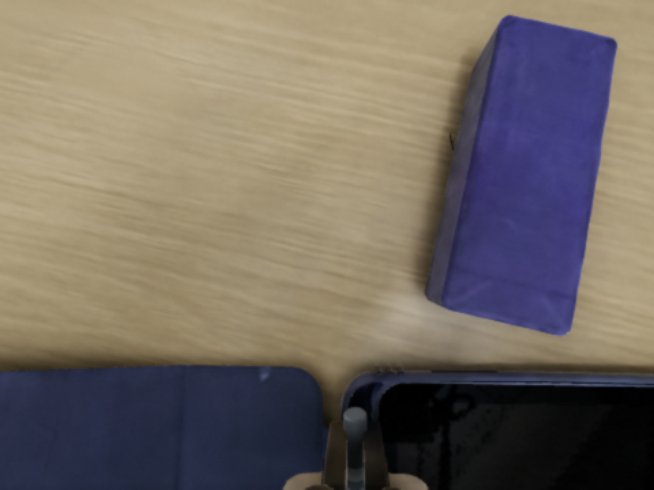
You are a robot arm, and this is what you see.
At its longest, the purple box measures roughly 0.122 metres.
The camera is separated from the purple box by 0.109 metres.
